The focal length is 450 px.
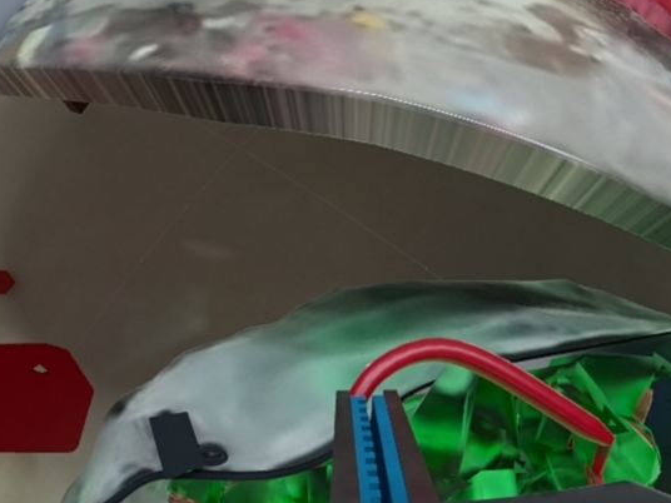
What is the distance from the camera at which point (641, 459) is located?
0.667 ft

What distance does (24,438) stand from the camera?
0.47 m

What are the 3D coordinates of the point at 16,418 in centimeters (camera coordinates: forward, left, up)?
(44.2, 40.7, -19.6)

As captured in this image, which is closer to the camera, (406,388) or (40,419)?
(406,388)

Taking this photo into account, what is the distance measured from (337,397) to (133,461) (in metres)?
0.16

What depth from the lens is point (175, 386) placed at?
25.3 cm

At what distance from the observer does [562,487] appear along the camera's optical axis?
0.684ft

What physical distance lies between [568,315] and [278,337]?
176mm

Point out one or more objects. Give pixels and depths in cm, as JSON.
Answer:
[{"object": "red strip", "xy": [506, 369], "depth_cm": 11.6}]

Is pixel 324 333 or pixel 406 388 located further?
pixel 324 333

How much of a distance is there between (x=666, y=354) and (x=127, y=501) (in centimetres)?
40.2

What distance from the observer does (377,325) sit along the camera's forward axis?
257 millimetres

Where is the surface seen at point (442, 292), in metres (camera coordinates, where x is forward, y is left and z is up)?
(0.276, -0.067, -0.025)

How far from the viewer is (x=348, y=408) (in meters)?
0.10

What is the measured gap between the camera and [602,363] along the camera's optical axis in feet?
0.82

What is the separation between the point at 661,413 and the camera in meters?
0.27

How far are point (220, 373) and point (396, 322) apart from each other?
0.11 meters
